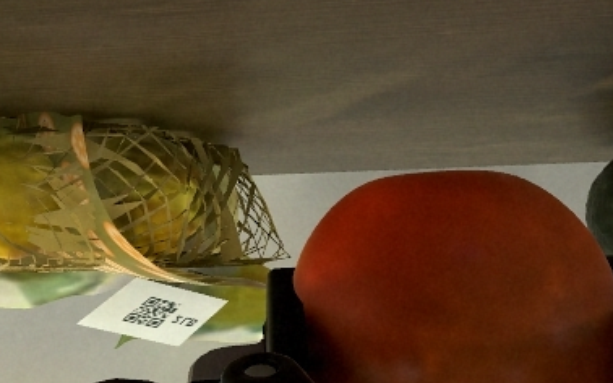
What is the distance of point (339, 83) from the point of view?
0.260 metres

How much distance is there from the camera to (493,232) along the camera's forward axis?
133 millimetres

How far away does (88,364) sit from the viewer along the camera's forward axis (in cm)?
57.2

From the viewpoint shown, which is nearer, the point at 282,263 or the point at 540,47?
the point at 540,47

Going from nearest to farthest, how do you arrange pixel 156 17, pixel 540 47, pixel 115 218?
pixel 156 17 → pixel 540 47 → pixel 115 218

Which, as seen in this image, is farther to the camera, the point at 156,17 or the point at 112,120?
the point at 112,120

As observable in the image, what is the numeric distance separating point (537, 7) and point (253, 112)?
127mm

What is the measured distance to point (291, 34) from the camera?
20.9cm

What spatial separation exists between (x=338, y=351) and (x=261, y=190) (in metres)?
0.438

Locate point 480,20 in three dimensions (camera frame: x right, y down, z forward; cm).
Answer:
(4.1, -4.0, 20.3)

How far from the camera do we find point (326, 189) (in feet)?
1.869

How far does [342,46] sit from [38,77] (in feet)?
0.292

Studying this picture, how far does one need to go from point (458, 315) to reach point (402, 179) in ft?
0.094

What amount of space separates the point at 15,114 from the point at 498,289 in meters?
0.211

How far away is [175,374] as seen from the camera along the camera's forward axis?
0.567 metres

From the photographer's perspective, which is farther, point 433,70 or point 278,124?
point 278,124

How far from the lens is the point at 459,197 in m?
0.138

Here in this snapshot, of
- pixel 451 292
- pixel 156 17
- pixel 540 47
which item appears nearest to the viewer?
pixel 451 292

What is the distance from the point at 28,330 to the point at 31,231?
325 millimetres

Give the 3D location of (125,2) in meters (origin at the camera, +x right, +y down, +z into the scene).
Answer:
(-0.039, -0.041, 0.182)

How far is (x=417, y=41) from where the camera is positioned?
0.716 ft

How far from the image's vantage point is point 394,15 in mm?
197

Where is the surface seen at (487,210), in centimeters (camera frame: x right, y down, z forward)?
(2.9, 0.3, 13.6)
